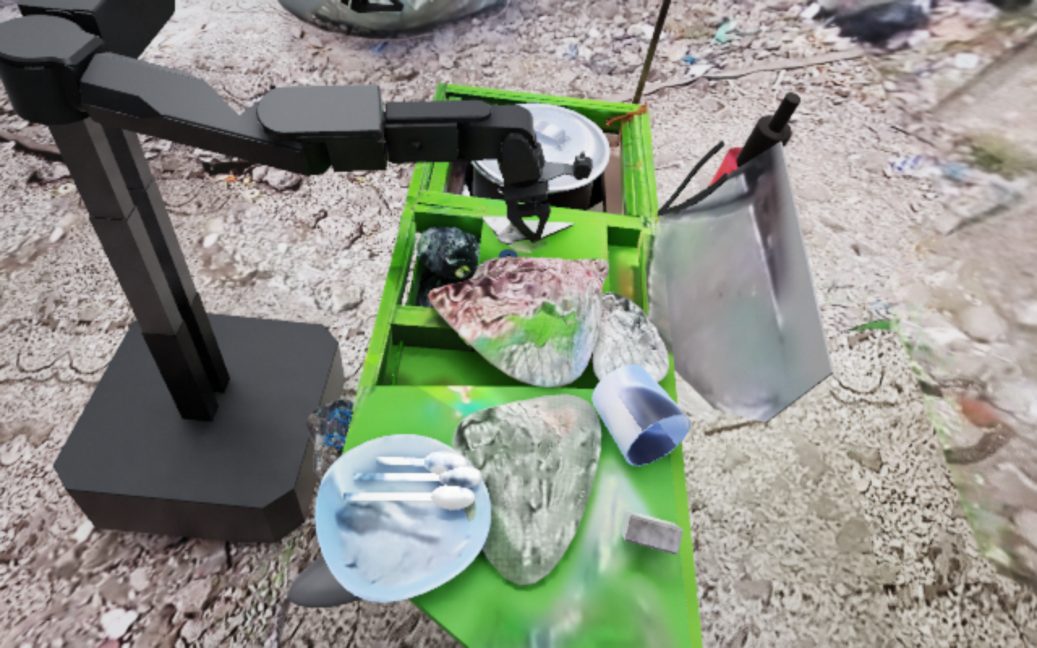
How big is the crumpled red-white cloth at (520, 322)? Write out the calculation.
Actual size ≈ 22.2 cm
Edge pixels: (445, 322), (599, 322)
Apparent size = 599 - 445 = 154 px
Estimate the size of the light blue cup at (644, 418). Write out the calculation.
Actual size ≈ 13.4 cm
Edge pixels: (615, 369), (667, 455)
Apparent size = sqrt((667 - 615)^2 + (455 - 369)^2) = 100 px
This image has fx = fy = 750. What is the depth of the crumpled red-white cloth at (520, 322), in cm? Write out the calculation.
Depth = focal length * actual size / apparent size = 750 * 22.2 / 154 = 108.1 cm
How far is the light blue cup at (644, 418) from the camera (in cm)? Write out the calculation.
Depth = focal length * actual size / apparent size = 750 * 13.4 / 100 = 100.5 cm
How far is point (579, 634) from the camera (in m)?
0.82
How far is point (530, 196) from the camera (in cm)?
112.2
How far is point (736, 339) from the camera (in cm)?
103.7
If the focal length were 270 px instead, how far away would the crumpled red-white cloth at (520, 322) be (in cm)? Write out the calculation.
Depth = focal length * actual size / apparent size = 270 * 22.2 / 154 = 38.9 cm
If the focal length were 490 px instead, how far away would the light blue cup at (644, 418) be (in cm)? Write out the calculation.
Depth = focal length * actual size / apparent size = 490 * 13.4 / 100 = 65.7 cm
